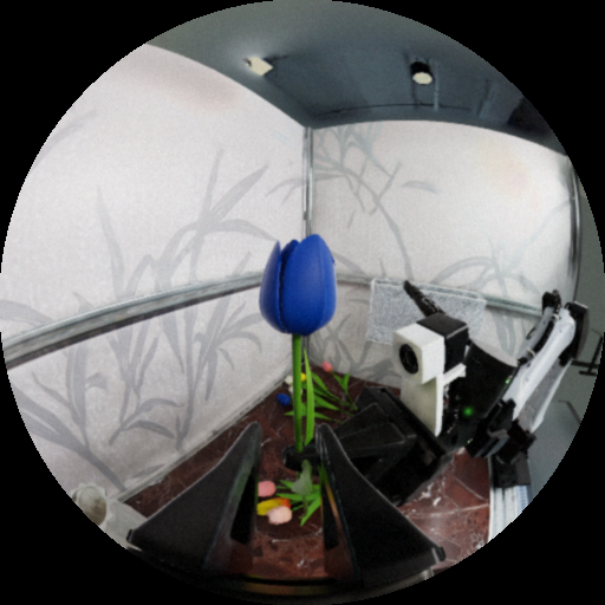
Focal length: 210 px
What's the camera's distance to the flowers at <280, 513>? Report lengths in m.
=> 0.212
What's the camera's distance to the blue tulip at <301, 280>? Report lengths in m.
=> 0.078
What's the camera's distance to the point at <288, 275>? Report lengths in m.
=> 0.077
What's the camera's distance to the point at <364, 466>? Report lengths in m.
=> 0.117
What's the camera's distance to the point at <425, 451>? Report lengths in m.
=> 0.101
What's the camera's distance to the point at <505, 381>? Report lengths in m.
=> 0.111
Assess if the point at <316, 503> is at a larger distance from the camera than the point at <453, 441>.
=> Yes
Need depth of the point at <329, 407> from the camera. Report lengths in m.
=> 0.562
